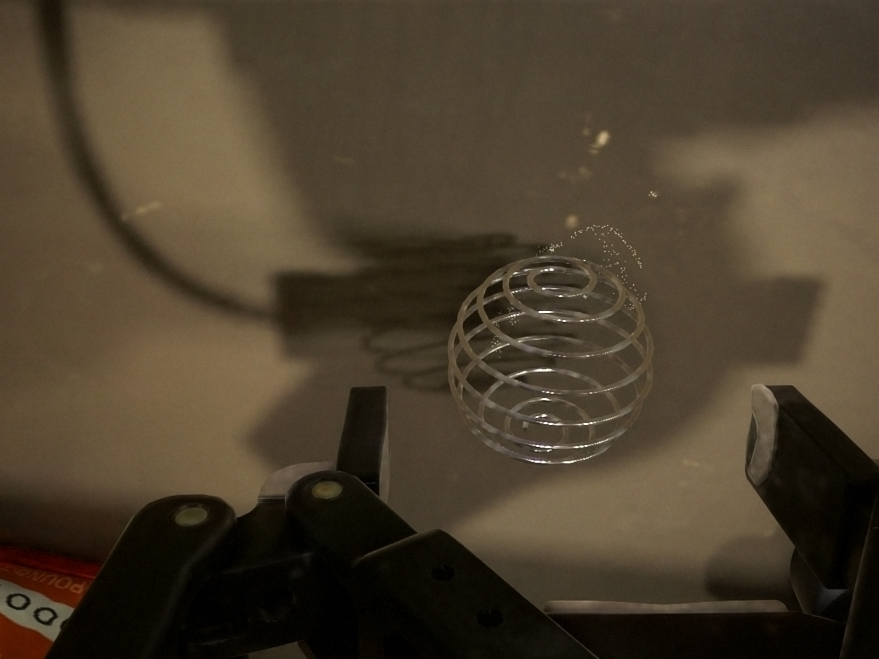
The up/down offset of the spot at pixel <71, 596> from the tool axis, in the gripper frame, is 0.11 meters down.
The spot at pixel <279, 270> lies to the gripper's left.
The forward offset of the spot at pixel <279, 270> from the gripper's fingertips along the gripper's pointing direction is 0.07 meters.
In this camera frame, the fingers aim at the spot at pixel <279, 270> once they move up.
From the fingertips, the distance to the spot at pixel <419, 311> comes to 0.07 meters.
